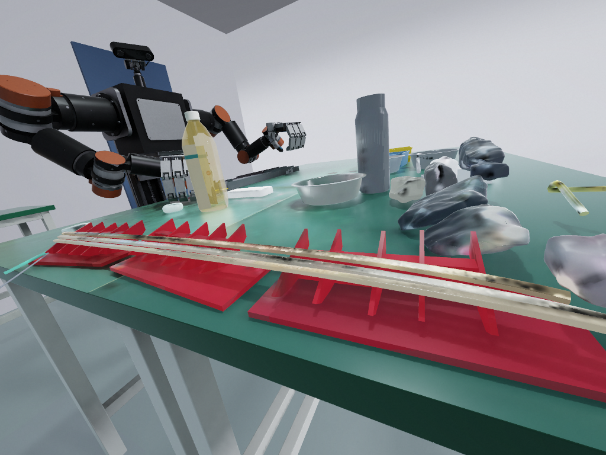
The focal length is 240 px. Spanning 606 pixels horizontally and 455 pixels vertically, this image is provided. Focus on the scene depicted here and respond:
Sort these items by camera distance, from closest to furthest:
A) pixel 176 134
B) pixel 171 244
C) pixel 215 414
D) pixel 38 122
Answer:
pixel 171 244 → pixel 215 414 → pixel 38 122 → pixel 176 134

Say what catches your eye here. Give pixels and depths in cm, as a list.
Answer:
- long thin bar (553,294): 11.8 cm
- dark grey bottle (371,153): 50.6 cm
- metal bowl (326,194): 46.6 cm

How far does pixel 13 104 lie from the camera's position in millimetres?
737

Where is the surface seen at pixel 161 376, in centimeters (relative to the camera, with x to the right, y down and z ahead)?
(-21.2, 22.3, 35.5)

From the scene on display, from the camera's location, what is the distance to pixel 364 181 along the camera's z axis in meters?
0.536

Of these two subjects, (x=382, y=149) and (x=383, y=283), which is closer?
(x=383, y=283)

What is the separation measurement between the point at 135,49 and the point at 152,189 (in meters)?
0.678

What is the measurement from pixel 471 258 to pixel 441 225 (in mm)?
83

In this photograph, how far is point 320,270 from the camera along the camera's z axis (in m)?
0.174

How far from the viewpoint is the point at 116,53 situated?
40.46 inches

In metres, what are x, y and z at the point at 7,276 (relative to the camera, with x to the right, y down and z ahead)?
(-0.492, 0.081, 0.395)

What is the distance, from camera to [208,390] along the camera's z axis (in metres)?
0.331

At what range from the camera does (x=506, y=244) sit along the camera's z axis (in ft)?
0.551

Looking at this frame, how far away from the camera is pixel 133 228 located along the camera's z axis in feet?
1.237

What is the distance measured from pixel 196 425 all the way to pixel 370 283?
0.353 metres

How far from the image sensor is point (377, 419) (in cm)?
12.7

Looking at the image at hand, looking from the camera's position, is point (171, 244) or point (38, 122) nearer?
point (171, 244)

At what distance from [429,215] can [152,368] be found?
426 mm
